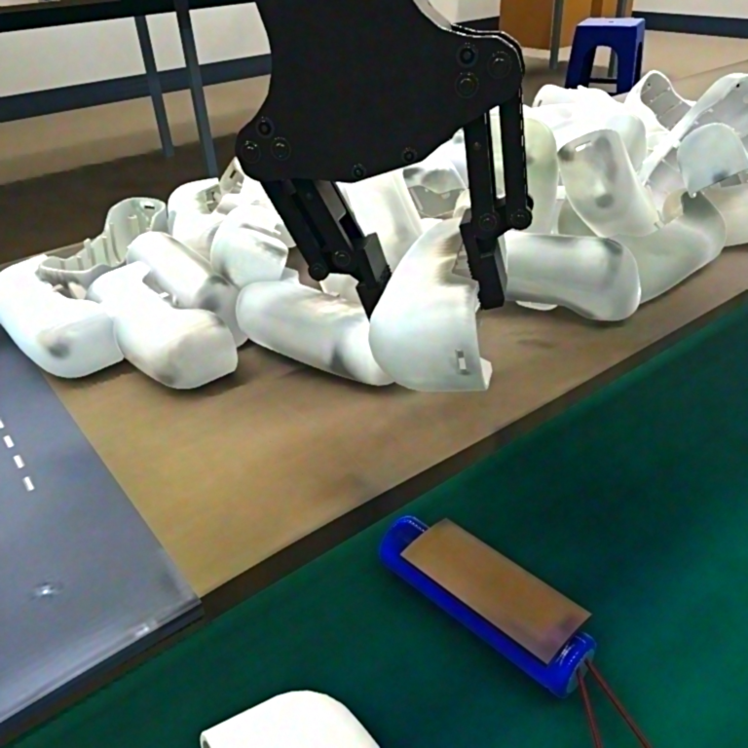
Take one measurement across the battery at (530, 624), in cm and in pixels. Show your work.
Real size ≈ 2.3 cm
Opposite edges: (504, 655), (558, 592)
Size in the image = sqrt((558 - 504)^2 + (655 - 592)^2) = 83 px
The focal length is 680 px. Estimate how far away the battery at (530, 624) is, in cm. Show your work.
Depth = focal length * real size / size in the image = 680 * 2.3 / 83 = 18.8 cm
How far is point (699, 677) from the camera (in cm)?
18.6
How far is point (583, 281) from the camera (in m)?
0.303
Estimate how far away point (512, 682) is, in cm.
18.8
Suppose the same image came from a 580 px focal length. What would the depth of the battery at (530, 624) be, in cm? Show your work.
Depth = focal length * real size / size in the image = 580 * 2.3 / 83 = 16.1 cm
